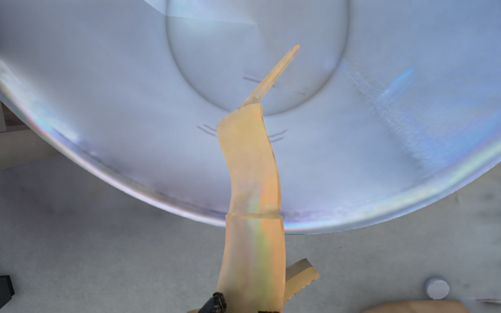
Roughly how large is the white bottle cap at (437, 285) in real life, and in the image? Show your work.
Real size ≈ 3.7 cm
Endpoints: (428, 295), (444, 279)
Size in the image = √((444 − 428)² + (295 − 279)²) = 23 px
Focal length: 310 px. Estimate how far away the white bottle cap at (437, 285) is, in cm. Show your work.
Distance = focal length × real size / size in the image = 310 × 3.7 / 23 = 49.9 cm
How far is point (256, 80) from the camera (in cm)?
46.4
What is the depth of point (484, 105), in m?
0.161
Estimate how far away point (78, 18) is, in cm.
22.8
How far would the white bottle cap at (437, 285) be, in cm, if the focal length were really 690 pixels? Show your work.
Distance = focal length × real size / size in the image = 690 × 3.7 / 23 = 111.0 cm
